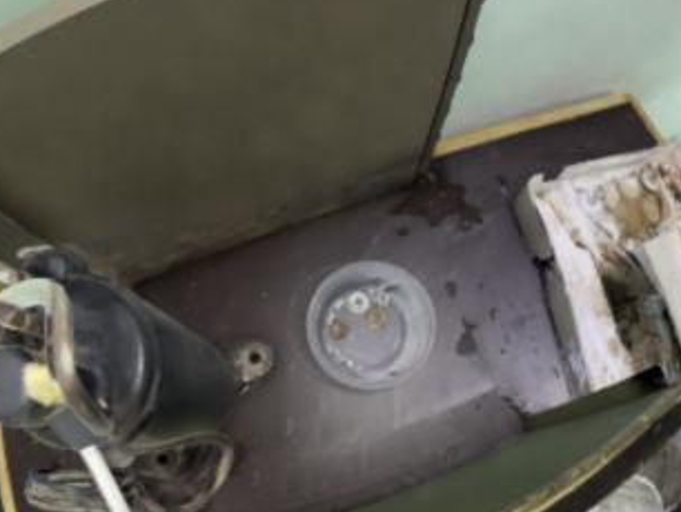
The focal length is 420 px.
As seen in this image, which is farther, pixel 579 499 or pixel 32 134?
pixel 32 134

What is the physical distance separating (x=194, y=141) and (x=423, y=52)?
0.535ft

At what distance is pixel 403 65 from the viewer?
264 millimetres

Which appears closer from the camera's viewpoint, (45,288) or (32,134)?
(45,288)

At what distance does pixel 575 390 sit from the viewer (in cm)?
37.5

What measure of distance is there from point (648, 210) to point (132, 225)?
0.58 meters

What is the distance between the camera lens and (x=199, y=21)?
0.558ft

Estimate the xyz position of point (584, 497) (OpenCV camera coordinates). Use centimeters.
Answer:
(12.1, 11.2, 15.8)

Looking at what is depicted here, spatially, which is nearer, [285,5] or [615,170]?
[285,5]

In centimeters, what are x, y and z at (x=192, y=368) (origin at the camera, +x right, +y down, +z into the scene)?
(-8.3, 6.6, 22.7)

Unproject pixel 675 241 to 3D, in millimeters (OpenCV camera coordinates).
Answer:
(300, -8, 297)

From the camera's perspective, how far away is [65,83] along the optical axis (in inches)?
6.40

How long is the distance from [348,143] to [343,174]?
0.155 ft

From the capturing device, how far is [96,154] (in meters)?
0.22

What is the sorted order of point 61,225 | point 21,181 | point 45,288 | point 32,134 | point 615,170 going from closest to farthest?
point 45,288 < point 32,134 < point 21,181 < point 61,225 < point 615,170

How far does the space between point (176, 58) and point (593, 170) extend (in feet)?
1.53

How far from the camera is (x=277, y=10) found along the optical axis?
18.4 centimetres

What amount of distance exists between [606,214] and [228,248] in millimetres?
439

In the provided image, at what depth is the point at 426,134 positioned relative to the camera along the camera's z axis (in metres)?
0.36

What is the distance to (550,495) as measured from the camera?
0.521 feet

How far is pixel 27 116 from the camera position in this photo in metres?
0.17

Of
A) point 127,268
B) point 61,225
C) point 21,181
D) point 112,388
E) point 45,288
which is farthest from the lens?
point 127,268

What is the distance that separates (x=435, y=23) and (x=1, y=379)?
30.2 cm
